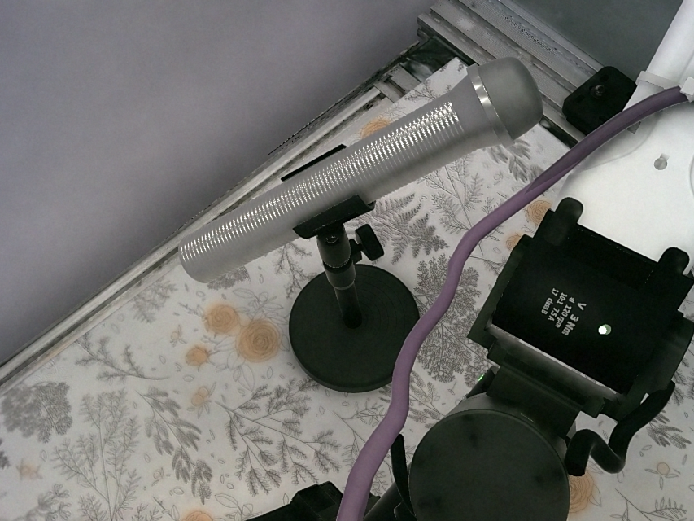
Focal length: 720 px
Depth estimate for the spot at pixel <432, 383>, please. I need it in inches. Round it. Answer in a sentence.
The z-distance from the camera to the spot at pixel <432, 383> is 24 inches.
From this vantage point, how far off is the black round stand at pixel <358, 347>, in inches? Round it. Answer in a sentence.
From the lens, the black round stand at pixel <358, 347> is about 24 inches away.
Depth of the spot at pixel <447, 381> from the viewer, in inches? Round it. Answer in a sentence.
The spot at pixel <447, 381> sits 24 inches from the camera.
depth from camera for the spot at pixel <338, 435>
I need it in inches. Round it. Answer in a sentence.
The distance from the camera to the spot at pixel <338, 435> is 24 inches.
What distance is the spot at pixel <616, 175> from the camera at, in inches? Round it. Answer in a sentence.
Looking through the camera, the spot at pixel <616, 175> is about 12 inches away.
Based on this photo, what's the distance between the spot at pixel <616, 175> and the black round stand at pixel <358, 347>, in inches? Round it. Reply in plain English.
Straight-line distance, the spot at pixel <616, 175> to the black round stand at pixel <358, 347>: 13 inches.
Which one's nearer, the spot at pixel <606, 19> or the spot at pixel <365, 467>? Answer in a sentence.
Of the spot at pixel <606, 19> and the spot at pixel <365, 467>, the camera is closer to the spot at pixel <365, 467>.
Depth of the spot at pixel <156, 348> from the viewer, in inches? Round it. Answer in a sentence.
The spot at pixel <156, 348> has a depth from the camera of 25 inches.
